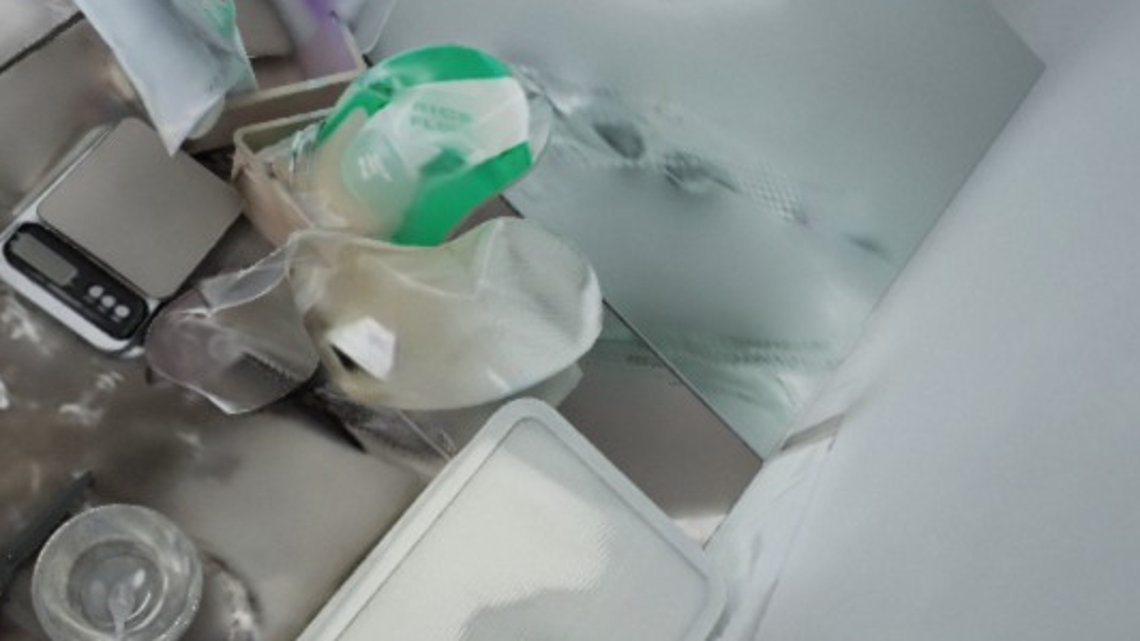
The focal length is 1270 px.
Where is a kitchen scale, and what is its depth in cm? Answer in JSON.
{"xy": [91, 264], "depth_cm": 116.0}
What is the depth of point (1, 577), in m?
1.062
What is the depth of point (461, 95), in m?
1.161
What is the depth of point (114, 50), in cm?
100.6
